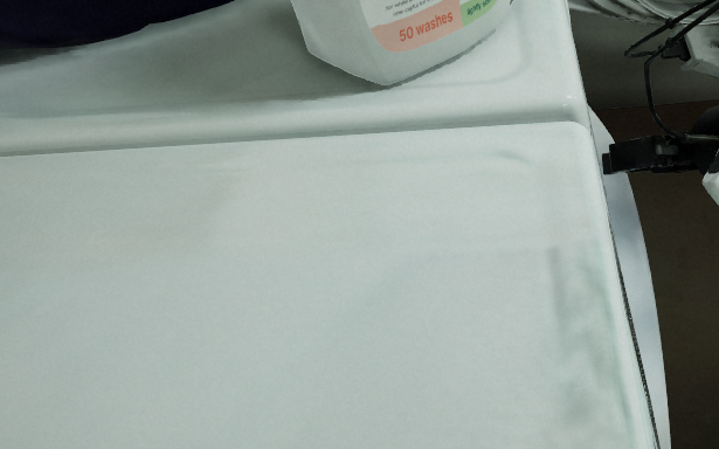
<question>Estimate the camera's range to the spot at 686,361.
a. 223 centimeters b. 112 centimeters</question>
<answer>a.</answer>
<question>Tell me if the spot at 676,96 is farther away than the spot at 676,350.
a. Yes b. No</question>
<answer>a.</answer>
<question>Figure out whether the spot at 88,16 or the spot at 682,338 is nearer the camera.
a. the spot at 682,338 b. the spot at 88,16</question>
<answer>b.</answer>
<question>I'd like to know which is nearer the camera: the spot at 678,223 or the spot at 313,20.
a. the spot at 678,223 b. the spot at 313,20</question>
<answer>b.</answer>
